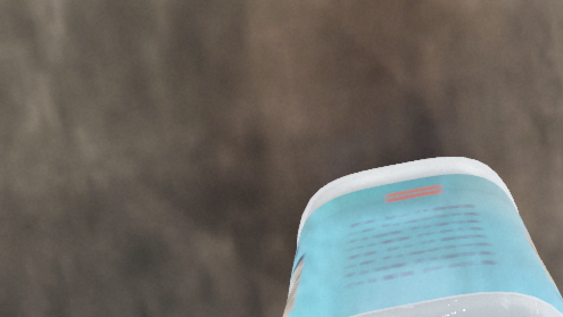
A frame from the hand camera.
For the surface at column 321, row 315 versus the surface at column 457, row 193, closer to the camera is the surface at column 321, row 315.
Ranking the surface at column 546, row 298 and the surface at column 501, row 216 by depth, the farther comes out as the surface at column 501, row 216.
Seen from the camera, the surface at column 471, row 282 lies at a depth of 20.0 cm.
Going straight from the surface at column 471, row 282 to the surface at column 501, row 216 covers 4.4 cm.
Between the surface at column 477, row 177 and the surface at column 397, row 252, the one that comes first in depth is the surface at column 397, row 252.
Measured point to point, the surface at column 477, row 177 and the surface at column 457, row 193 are 1.7 cm apart.
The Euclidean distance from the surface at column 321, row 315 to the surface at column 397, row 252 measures 2.7 cm.
